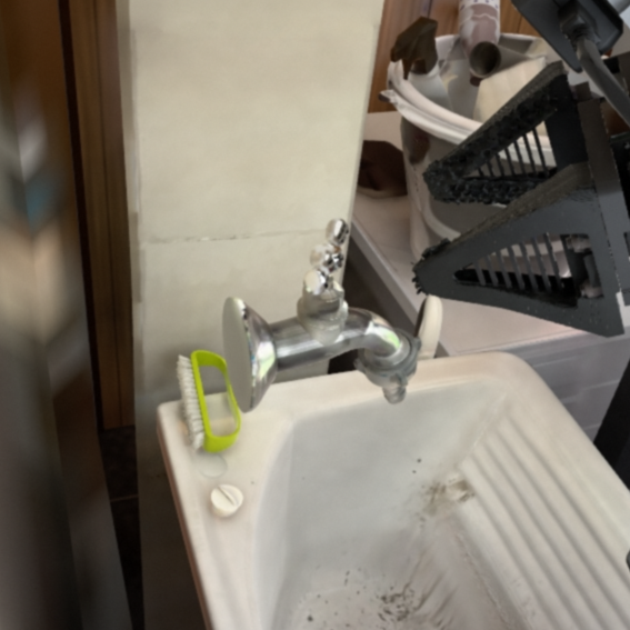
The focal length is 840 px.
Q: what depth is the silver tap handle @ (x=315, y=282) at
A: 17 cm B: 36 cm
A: B
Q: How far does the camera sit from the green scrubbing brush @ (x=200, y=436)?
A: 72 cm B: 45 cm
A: A
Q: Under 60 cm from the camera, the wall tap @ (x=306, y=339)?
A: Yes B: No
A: A
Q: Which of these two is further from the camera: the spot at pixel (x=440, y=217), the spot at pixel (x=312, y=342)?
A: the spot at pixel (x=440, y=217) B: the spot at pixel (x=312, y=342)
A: A
